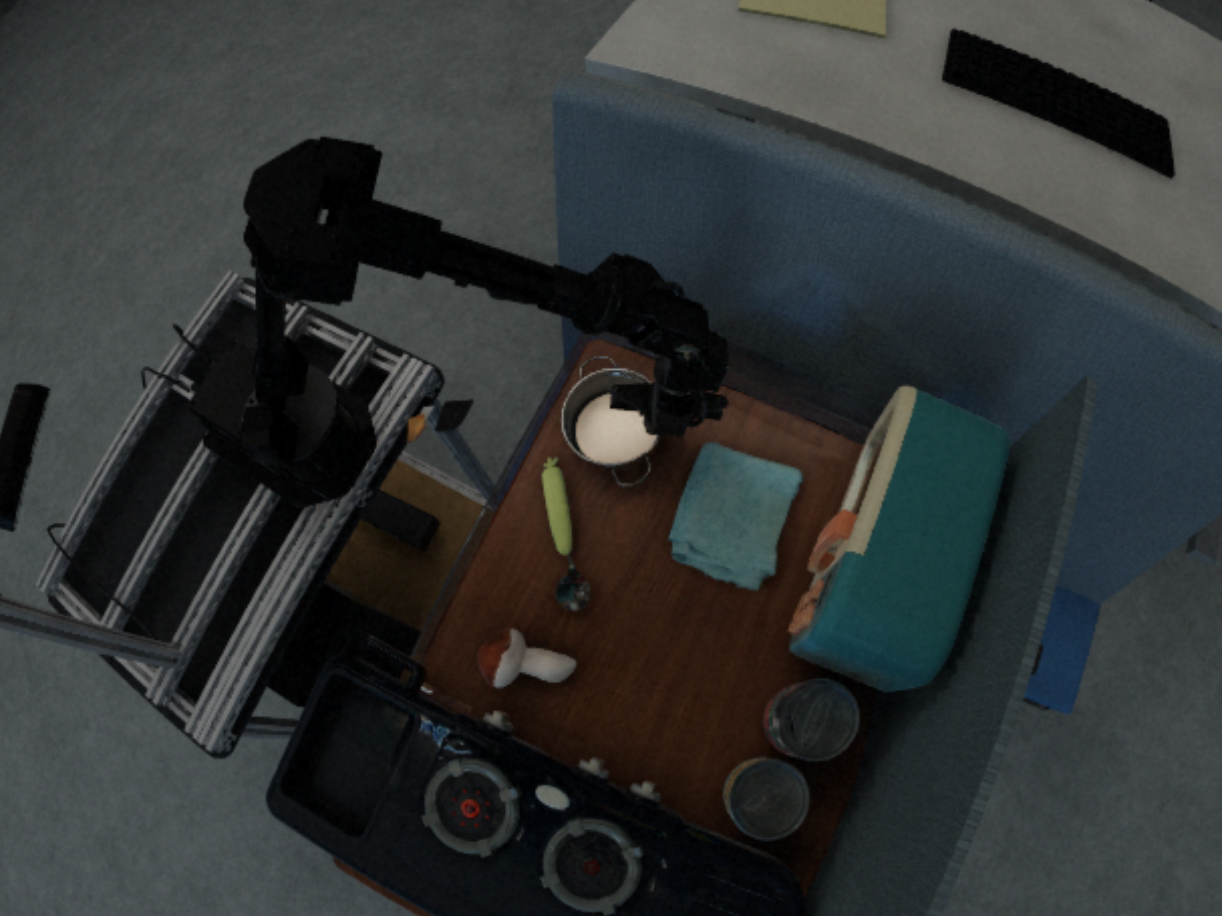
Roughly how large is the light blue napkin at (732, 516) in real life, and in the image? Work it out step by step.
Real size ≈ 12.1 cm
Edges: (714, 577), (752, 455)
Apparent size = √((752 - 714)² + (577 - 455)²) = 128 px
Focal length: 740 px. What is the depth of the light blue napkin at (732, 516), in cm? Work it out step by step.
Distance = focal length × real size / apparent size = 740 × 12.1 / 128 = 70.0 cm
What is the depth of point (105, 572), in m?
0.71
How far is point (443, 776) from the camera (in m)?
0.56
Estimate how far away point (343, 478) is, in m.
0.68
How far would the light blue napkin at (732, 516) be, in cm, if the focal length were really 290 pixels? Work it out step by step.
Distance = focal length × real size / apparent size = 290 × 12.1 / 128 = 27.4 cm
